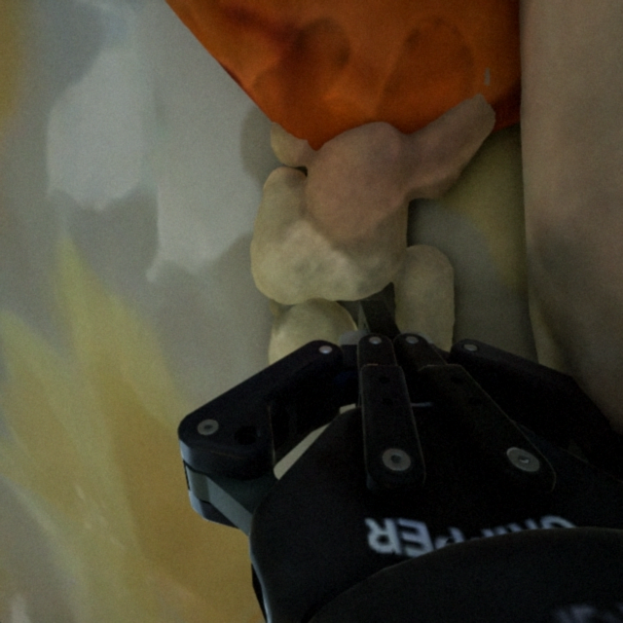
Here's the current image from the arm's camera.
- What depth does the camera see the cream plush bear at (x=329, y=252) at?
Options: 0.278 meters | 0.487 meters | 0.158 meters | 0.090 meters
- 0.158 meters
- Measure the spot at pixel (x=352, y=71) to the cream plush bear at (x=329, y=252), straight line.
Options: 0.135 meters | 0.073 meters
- 0.073 meters
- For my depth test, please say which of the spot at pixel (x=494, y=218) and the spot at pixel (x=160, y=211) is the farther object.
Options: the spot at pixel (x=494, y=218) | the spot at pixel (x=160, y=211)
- the spot at pixel (x=160, y=211)
